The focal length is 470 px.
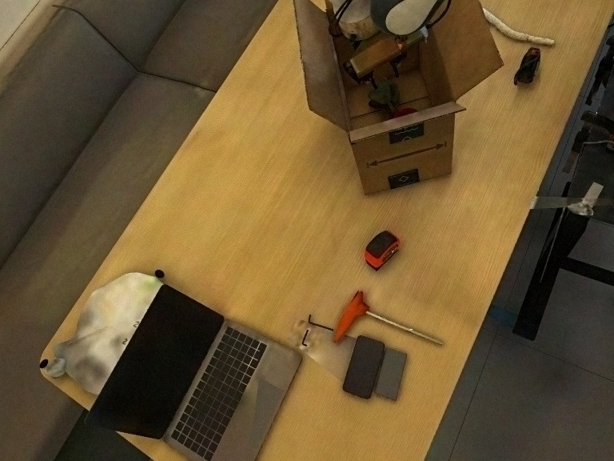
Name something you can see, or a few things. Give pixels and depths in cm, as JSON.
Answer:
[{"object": "phone", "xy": [374, 350], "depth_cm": 97.6}, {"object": "laptop", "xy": [128, 403], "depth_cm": 92.8}, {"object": "white rope", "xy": [504, 29], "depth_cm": 121.4}]

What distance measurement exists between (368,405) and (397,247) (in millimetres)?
332

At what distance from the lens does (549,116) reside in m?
1.102

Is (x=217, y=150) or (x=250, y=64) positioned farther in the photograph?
(x=250, y=64)

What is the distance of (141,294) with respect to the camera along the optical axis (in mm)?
1128

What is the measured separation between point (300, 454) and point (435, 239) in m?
0.531

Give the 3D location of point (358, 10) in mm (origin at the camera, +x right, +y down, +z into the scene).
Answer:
(90, -387, 831)

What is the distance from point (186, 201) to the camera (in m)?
1.263

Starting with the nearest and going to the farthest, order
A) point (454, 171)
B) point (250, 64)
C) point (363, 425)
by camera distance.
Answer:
point (363, 425) < point (454, 171) < point (250, 64)

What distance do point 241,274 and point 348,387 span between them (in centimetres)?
36.4

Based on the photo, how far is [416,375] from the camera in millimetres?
948

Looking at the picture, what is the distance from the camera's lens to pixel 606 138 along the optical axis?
1.020 m

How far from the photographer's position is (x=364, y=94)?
125.2 centimetres

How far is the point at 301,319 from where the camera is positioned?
1054mm

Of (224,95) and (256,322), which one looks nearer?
(256,322)

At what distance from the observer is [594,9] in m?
1.189

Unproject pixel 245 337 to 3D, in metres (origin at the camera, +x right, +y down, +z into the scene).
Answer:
(-0.138, 0.238, 1.057)

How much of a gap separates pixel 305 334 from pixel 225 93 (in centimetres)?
75.7
